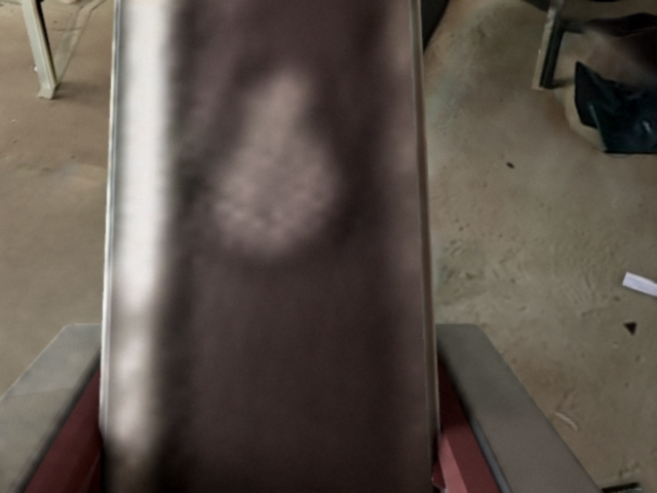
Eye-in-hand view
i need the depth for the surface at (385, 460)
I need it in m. 0.052m
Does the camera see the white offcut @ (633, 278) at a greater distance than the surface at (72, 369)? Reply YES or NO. YES
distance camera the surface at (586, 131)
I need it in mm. 1724mm
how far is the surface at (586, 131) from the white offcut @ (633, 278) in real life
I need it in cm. 46.3cm
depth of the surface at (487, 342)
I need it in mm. 68mm
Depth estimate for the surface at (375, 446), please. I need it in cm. 5.3cm
